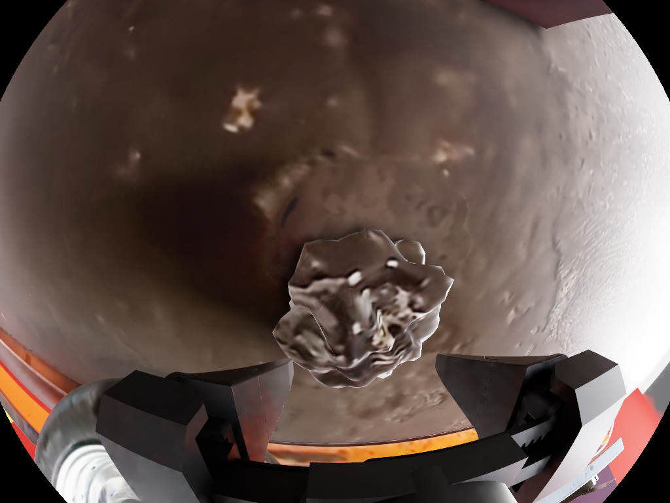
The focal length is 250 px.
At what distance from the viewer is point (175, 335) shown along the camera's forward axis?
0.583ft

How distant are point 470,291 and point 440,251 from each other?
0.148ft

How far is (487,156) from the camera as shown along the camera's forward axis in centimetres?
11.7

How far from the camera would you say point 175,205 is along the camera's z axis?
0.128m

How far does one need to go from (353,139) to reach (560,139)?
14.0 cm

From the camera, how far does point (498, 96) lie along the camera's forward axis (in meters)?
0.100

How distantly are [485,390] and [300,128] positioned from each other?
0.149 metres

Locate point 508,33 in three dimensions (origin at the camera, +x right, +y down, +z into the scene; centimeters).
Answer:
(9.9, -12.4, 8.0)

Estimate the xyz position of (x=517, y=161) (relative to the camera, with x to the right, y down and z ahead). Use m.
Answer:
(0.109, -0.054, 0.117)

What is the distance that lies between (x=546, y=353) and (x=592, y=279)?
0.105 meters

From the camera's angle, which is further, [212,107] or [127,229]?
[127,229]

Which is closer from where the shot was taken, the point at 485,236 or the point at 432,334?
the point at 485,236

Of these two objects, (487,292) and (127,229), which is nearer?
(127,229)

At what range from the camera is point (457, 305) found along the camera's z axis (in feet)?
0.545

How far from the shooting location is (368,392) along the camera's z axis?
21.4 centimetres

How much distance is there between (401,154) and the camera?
0.389ft

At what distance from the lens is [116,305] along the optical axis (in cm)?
16.5

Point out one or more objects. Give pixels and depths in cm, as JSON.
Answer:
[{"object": "dark metal scrap", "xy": [381, 315], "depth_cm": 13.9}]
